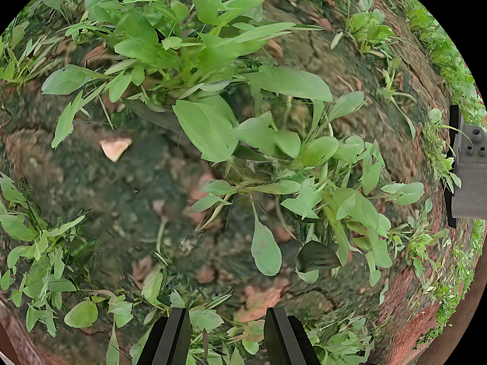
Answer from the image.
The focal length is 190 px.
Prompt: What lateral correction lines the TCP up with the reddish flat fragment in millimetres? Leave out the unit. Positive means right.
Response: +19

Prompt: What distance is the small green weed at x=270, y=257 from the camera at in millimetres? Leave out the unit.
Response: 94

Prompt: Sideways distance, fingertips to the small green weed at x=270, y=257 in millimetres? Leave out the unit. Count right as positive.
Response: +23

